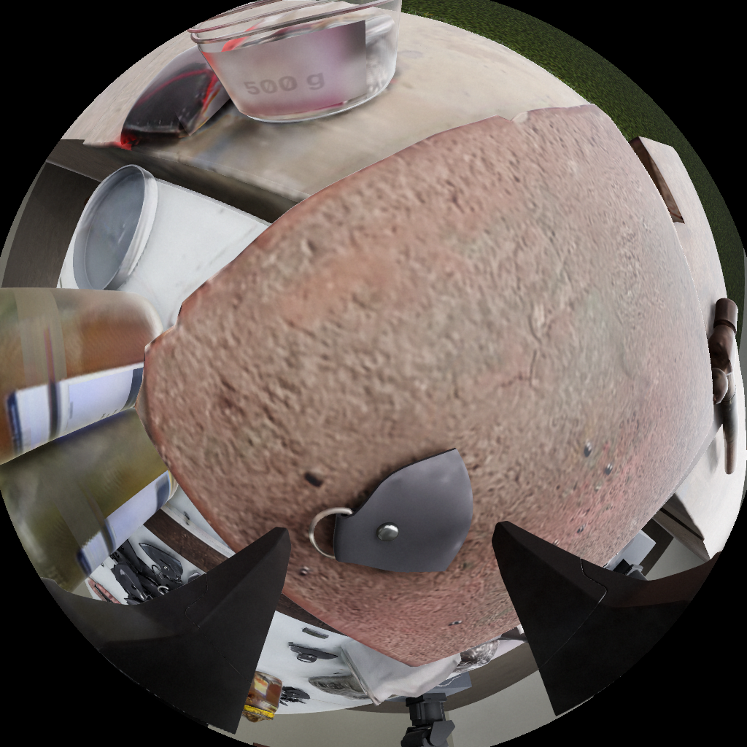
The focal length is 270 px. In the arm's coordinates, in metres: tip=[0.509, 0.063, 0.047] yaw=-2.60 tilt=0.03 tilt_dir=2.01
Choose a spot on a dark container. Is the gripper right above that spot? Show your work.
Dark container: at (192, 127)
Where the gripper would land: (393, 533)
Gap right in the image: about -0.129 m
Gap up in the image: about 0.216 m
Image right, in the arm's axes = (cos(yaw), sin(yaw)) = (cos(-2.60), sin(-2.60)) = (-0.857, -0.516)
Image up, in the arm's axes = (-sin(yaw), cos(yaw)) = (0.516, -0.857)
Move = gap right * image right + gap up * image up = -0.129 * (-0.857, -0.516) + 0.216 * (0.516, -0.857) = (0.222, -0.119) m
Target = tip + move = (0.509, 0.063) + (0.222, -0.119) = (0.731, -0.056) m
Length of the move = sqrt(0.222^2 + (-0.119)^2) = 0.252 m
Lined up (within 0.02 m)? 0.252 >= 0.02, so no
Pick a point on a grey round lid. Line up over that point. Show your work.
Grey round lid: at (101, 257)
Where the gripper would land: (393, 533)
Gap right in the image: about -0.235 m
Gap up in the image: about 0.143 m
Image right, in the arm's axes = (cos(yaw), sin(yaw)) = (cos(-2.60), sin(-2.60)) = (-0.857, -0.516)
Image up, in the arm's axes = (-sin(yaw), cos(yaw)) = (0.516, -0.857)
Move = gap right * image right + gap up * image up = -0.235 * (-0.857, -0.516) + 0.143 * (0.516, -0.857) = (0.275, -0.001) m
Target = tip + move = (0.509, 0.063) + (0.275, -0.001) = (0.784, 0.062) m
Length of the move = sqrt(0.275^2 + (-0.001)^2) = 0.275 m
Lined up before the move (within 0.02 m)? 0.275 >= 0.02, so no
